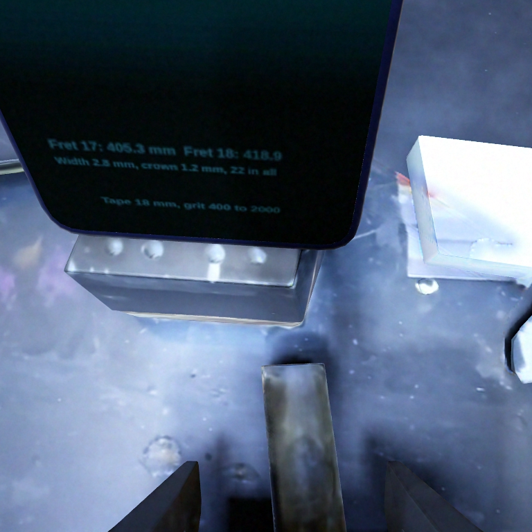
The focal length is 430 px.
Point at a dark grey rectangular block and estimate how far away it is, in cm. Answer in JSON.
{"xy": [297, 508], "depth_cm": 11.0}
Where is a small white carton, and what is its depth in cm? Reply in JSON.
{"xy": [451, 199], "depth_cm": 14.7}
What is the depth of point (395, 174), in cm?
16.8
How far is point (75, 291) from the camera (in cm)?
16.1
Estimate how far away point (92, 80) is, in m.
0.077
